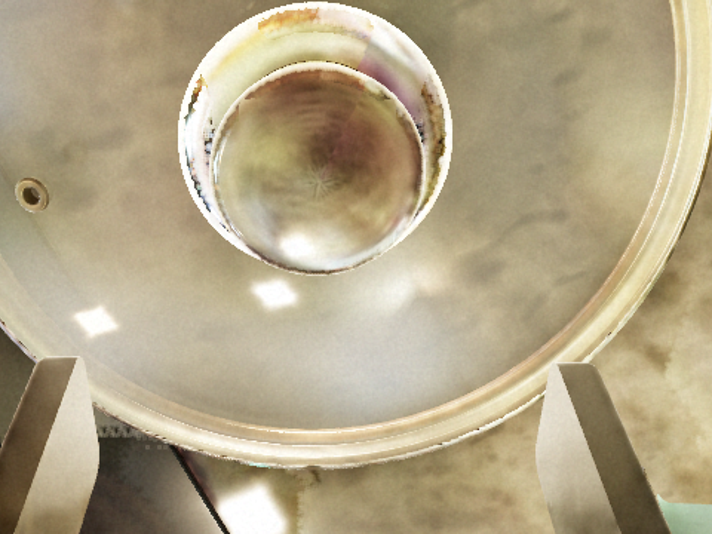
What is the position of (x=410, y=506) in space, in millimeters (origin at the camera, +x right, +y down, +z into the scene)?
(16, 71, 272)

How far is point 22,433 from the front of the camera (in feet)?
0.38

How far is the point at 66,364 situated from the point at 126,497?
0.15 m

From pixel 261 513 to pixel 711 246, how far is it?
148mm

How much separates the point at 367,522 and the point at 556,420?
0.15 meters

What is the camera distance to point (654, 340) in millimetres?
254

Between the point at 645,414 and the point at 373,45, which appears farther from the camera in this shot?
the point at 645,414

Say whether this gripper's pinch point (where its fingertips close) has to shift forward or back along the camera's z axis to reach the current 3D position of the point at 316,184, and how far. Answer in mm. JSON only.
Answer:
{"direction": "forward", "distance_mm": 30}

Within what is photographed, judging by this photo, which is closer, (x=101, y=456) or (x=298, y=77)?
(x=298, y=77)

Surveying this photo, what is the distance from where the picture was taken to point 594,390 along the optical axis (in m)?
0.13

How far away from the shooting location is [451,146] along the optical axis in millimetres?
204

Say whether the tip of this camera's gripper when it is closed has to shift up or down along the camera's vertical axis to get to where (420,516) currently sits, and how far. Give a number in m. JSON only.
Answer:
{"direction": "down", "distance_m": 0.057}

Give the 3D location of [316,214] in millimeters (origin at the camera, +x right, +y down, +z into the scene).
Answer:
(-8, -10, 177)

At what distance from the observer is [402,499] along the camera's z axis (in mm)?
271

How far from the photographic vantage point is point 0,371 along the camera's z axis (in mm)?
247

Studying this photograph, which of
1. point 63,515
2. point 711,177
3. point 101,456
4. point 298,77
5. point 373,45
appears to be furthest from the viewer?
point 101,456

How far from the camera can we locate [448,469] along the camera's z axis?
268mm

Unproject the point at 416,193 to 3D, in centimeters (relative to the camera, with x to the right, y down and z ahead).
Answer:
(1.2, -1.4, 17.9)

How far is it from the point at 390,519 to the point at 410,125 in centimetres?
14.3

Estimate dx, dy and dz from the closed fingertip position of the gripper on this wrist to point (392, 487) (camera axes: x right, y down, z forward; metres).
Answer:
(0.017, 0.047, 0.124)

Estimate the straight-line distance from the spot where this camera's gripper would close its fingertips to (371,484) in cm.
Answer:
13.2

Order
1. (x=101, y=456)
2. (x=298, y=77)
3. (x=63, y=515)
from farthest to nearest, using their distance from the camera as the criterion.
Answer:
(x=101, y=456)
(x=298, y=77)
(x=63, y=515)

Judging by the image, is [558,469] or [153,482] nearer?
[558,469]

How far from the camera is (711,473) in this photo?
0.27 m

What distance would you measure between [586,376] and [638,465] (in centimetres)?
1.8

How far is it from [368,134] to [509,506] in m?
0.15

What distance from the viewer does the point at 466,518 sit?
27.4cm
